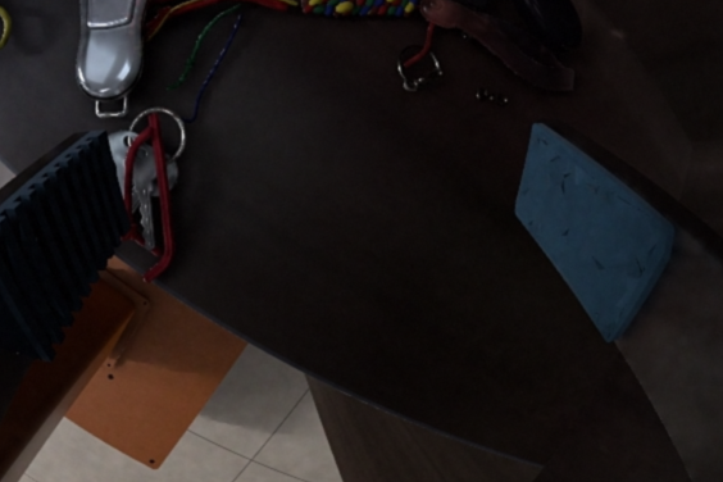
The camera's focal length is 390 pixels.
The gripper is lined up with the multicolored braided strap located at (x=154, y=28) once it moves 84 mm to the left and 22 mm up.
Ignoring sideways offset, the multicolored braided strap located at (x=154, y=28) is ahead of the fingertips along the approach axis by 131 mm.
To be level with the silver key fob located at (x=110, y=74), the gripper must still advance 104 mm.
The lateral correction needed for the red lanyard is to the left.
